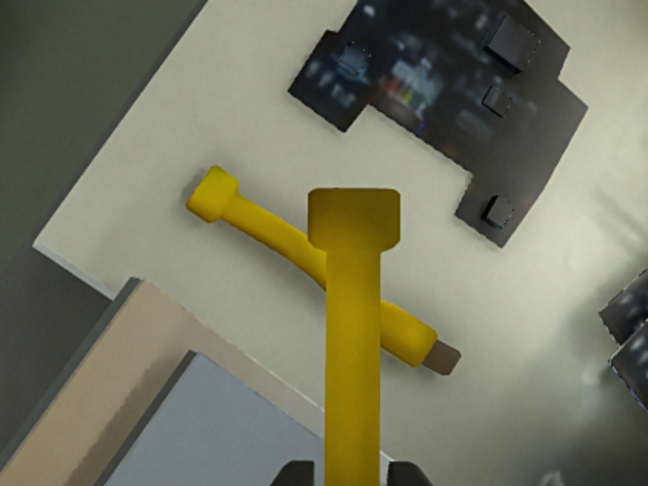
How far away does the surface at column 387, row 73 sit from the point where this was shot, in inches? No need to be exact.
approx. 9 in
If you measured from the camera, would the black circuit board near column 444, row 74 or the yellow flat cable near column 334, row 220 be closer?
the yellow flat cable
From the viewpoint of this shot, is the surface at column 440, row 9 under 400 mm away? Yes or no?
yes
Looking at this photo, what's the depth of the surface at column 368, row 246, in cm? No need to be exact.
approx. 12 cm
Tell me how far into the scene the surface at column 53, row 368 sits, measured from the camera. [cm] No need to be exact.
approx. 23 cm
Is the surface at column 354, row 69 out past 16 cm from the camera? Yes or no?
yes
